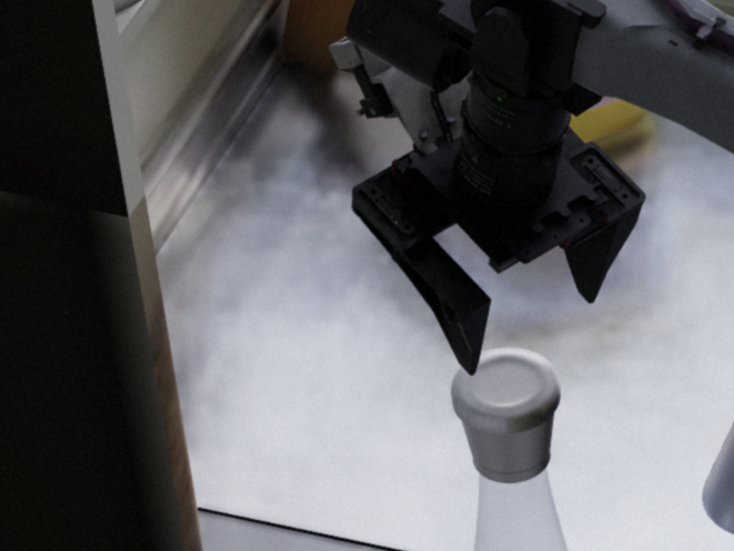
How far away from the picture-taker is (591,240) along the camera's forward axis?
2.184 m

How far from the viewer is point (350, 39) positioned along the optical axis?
2.090 metres

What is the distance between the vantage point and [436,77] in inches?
81.45

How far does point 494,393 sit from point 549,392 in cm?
3.2

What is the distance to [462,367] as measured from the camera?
2.179 m

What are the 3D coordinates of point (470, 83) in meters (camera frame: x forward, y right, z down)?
(2.166, 0.059, -0.109)

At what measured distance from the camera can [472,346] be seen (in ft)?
7.030

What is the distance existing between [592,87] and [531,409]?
29.9cm

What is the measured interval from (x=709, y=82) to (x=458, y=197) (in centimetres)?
21.6

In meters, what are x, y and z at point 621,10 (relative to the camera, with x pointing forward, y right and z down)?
(1.970, 0.131, -0.137)

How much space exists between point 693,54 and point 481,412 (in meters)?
0.355

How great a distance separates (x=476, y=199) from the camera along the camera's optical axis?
2.114 meters

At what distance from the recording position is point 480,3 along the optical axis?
2001 millimetres

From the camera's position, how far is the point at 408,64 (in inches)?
81.51

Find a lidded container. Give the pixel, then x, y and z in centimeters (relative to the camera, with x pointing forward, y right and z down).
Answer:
(491, 397), at (224.8, 7.3, 7.2)
